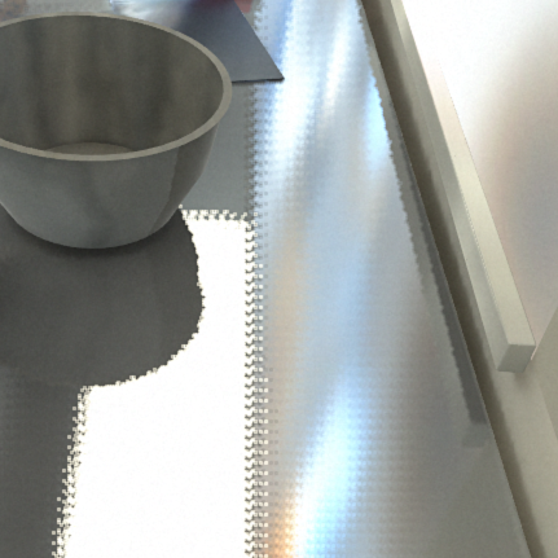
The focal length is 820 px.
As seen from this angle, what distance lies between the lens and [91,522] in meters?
0.485

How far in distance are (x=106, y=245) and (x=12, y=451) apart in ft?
0.643

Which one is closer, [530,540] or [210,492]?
[210,492]

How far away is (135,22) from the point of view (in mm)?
704

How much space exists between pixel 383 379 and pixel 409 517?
0.110 metres

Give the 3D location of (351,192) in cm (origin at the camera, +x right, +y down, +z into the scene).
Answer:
(6.7, -8.2, 77.1)

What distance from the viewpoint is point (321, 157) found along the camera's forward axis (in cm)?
80.7

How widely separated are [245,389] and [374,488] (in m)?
0.110

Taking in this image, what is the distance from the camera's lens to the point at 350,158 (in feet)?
2.665

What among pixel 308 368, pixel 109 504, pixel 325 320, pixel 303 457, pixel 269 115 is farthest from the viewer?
pixel 269 115

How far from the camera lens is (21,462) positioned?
50.5cm

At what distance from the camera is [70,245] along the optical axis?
64.4 cm

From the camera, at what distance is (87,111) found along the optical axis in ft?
2.431

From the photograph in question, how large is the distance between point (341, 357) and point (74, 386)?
196 millimetres

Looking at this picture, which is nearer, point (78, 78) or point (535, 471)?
point (535, 471)

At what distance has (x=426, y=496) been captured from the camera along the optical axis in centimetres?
53.8

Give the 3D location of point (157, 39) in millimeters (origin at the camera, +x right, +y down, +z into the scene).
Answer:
(-107, -211, 706)

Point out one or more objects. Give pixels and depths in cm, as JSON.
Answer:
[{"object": "grey round container", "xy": [118, 137], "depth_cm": 75.1}]
